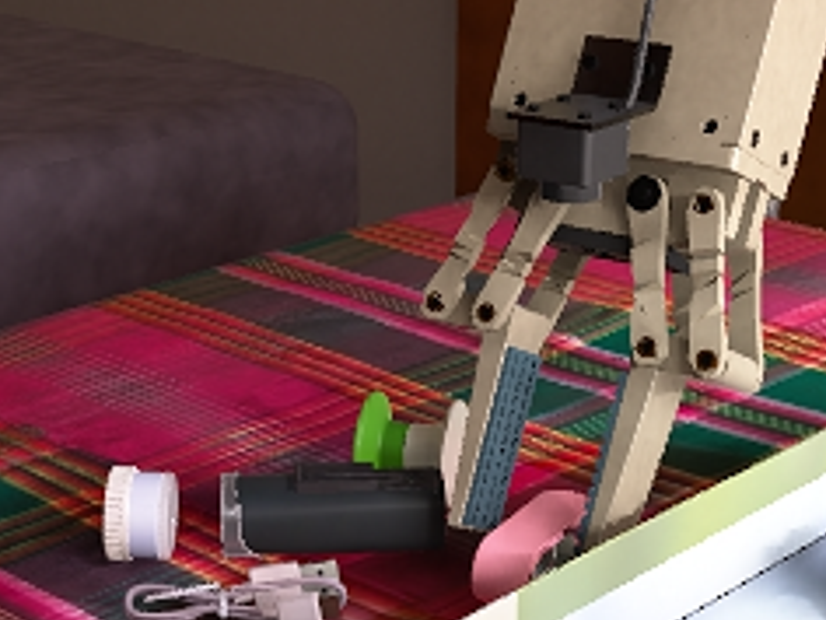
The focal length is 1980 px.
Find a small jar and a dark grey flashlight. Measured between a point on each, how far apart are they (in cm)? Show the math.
Small jar: pixel (155, 520), depth ≈ 59.2 cm
Dark grey flashlight: pixel (292, 527), depth ≈ 59.9 cm
Offset across the image ≈ 4.0 cm
Depth offset = 59.9 - 59.2 = 0.7 cm
Total distance = sqrt(offset across the image^2 + depth offset^2) = sqrt(4.0^2 + 0.7^2) = 4.1 cm
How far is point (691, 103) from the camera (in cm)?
54.6
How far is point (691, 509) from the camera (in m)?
0.55
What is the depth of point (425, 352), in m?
0.78
